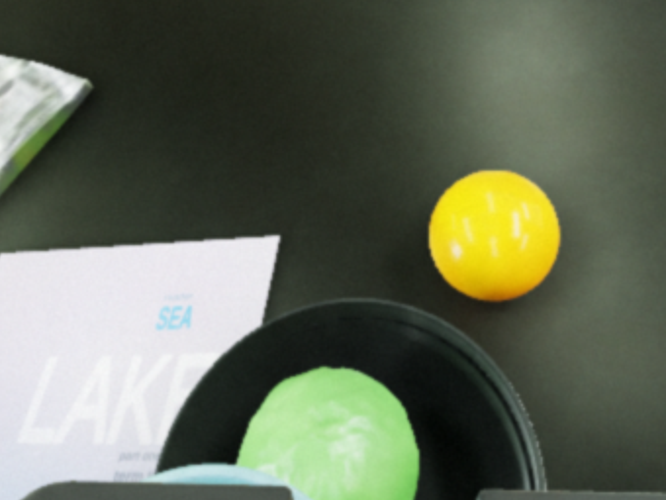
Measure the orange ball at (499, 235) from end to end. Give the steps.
Real size ~ 7.5 cm
Endpoints: (429, 235), (559, 235)
Apparent size = 559 - 429 = 130 px
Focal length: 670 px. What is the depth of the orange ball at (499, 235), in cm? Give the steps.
Depth = focal length * real size / apparent size = 670 * 7.5 / 130 = 38.7 cm
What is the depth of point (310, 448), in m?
0.261
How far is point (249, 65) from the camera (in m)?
0.583
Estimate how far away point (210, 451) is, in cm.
32.2
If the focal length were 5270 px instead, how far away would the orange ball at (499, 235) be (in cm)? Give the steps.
Depth = focal length * real size / apparent size = 5270 * 7.5 / 130 = 304.0 cm
